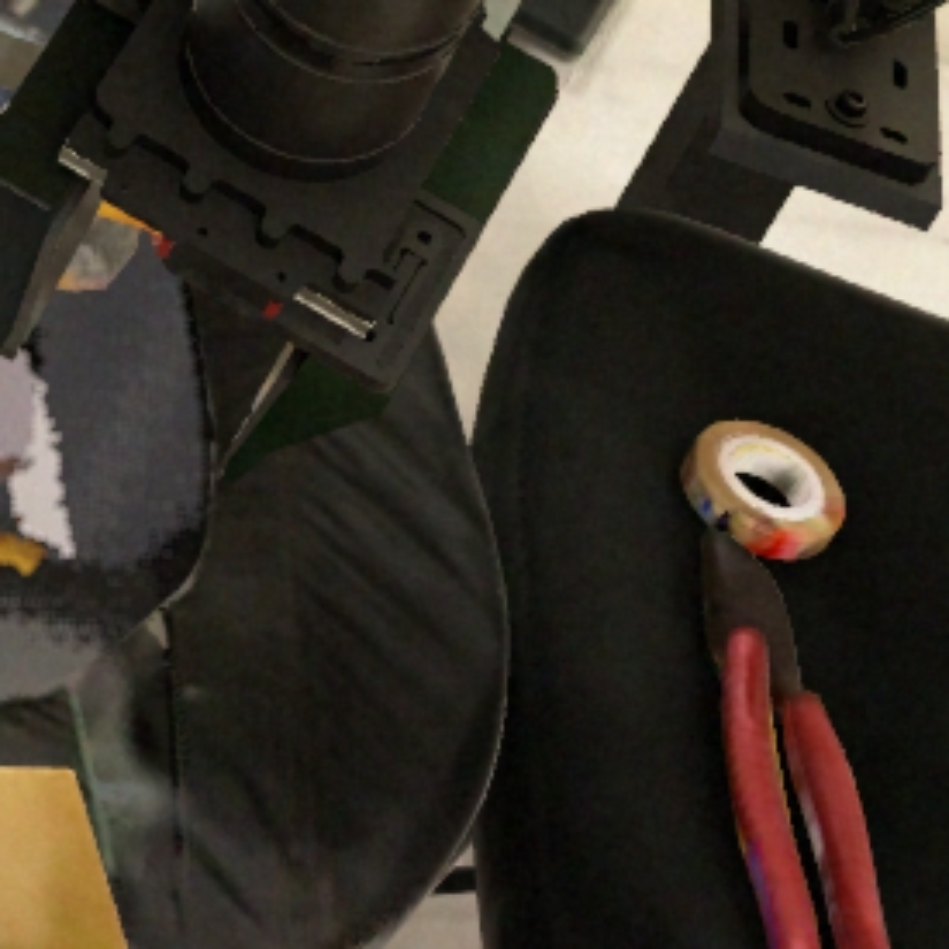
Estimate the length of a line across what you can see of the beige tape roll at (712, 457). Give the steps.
Actual span: about 5.0 cm
Opposite edges: (694, 444), (834, 533)
Apparent span = sqrt((834 - 694)^2 + (533 - 444)^2) = 166 px
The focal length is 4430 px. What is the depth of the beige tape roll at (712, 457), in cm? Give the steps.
Depth = focal length * actual span / apparent span = 4430 * 5.0 / 166 = 133.4 cm
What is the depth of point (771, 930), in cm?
121.4
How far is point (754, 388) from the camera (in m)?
1.407
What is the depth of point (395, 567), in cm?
122.1
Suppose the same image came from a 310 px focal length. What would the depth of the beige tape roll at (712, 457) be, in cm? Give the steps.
Depth = focal length * actual span / apparent span = 310 * 5.0 / 166 = 9.3 cm
